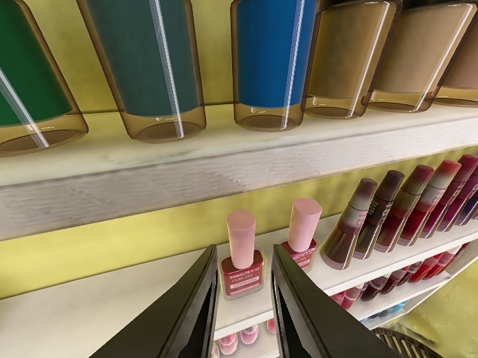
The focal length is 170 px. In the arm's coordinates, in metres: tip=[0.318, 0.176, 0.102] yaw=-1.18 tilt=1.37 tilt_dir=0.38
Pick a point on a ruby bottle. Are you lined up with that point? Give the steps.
Ruby bottle: at (249, 278)
Where the gripper would land if lowered vertically: (243, 313)
Offset right in the image ≈ 0.004 m
Offset up in the image ≈ 0.013 m
Image right, in the arm's axes = (cos(yaw), sin(yaw)) = (cos(-1.18), sin(-1.18)) = (0.381, -0.925)
Image up, in the arm's axes = (-sin(yaw), cos(yaw)) = (0.925, 0.381)
Move = offset right × image right + offset up × image up = 0.004 × (0.381, -0.925) + 0.013 × (0.925, 0.381) = (0.014, 0.001) m
Goal = tip + move = (0.318, 0.176) + (0.014, 0.001) = (0.332, 0.177) m
Distance to move = √(0.014² + 0.001²) = 0.014 m
Lined up (within 0.02 m)? 0.014 < 0.02, so yes
